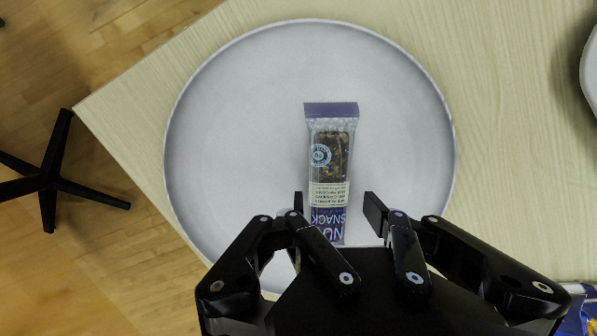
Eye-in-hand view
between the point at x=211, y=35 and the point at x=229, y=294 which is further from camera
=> The point at x=211, y=35.
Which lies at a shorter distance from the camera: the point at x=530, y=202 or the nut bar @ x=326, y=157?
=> The nut bar @ x=326, y=157.
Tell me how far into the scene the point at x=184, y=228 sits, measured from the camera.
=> Roughly 7.3 inches.
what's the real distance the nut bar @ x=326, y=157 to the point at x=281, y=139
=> Roughly 1.8 inches.
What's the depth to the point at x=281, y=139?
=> Roughly 6.8 inches.
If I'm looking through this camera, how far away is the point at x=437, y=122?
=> Roughly 6.4 inches.
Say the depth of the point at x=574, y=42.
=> Roughly 6.1 inches.
